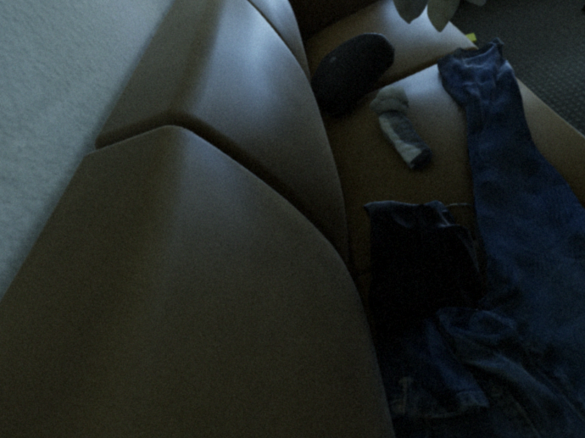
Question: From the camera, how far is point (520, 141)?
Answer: 22.3 inches

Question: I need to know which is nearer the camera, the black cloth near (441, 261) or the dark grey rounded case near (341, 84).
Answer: the black cloth

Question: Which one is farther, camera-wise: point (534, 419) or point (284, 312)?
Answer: point (534, 419)

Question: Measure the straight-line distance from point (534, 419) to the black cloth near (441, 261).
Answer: 7.7 inches

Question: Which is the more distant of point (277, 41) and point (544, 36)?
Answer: point (544, 36)

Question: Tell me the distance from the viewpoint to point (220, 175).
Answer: 12.1 inches

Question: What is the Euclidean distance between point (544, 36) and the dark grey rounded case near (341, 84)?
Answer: 51.1 inches

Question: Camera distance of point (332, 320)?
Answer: 12.7 inches

